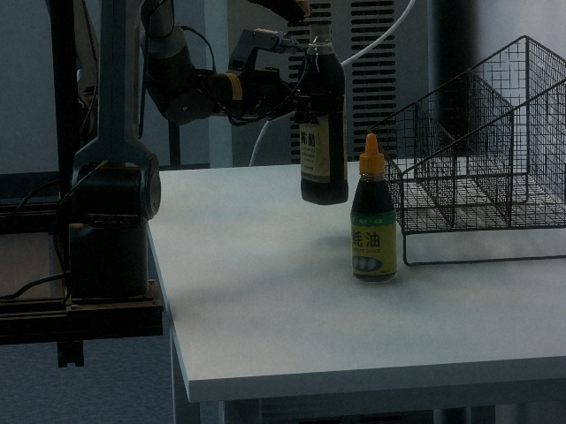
Which one is closer up, the surface at (x=334, y=46) or the seasoning bottle @ (x=370, y=227)? seasoning bottle @ (x=370, y=227)
What's the length of the vector from the seasoning bottle @ (x=370, y=227) to the black wire rack @ (x=464, y=229), in m? Digits only. 0.15
Less than 1.2 meters from the camera: is that where the surface at (x=186, y=257) is? No.
camera to the black wire rack @ (x=464, y=229) distance pls
Give it in m. Digits only. 2.81
I want to know how far the surface at (x=351, y=274) is from the surface at (x=334, y=46). Give it in m. Digits only. 0.96
